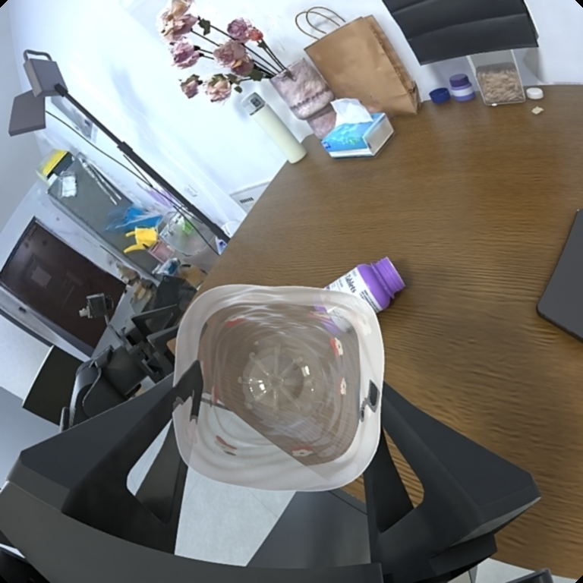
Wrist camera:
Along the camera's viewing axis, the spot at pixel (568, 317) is 0.162 metres out.
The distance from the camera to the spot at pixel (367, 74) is 0.515 metres.
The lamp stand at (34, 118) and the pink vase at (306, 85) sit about 0.998 metres from each other.
